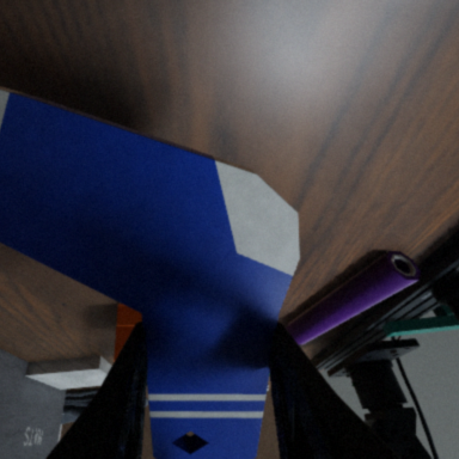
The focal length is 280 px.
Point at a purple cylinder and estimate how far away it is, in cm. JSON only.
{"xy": [317, 317], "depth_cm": 33.3}
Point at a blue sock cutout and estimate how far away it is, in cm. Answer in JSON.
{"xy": [103, 175], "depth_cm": 8.2}
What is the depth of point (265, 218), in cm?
8.7
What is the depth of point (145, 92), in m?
0.125
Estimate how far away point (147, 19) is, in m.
0.104
